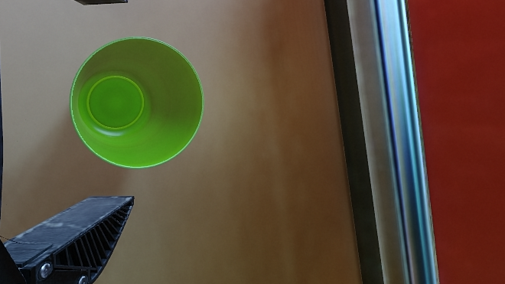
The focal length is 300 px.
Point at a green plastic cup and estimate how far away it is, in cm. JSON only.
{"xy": [157, 91], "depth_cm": 24.9}
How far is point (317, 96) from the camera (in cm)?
37.8
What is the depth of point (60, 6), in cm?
22.8
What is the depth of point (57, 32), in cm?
22.7
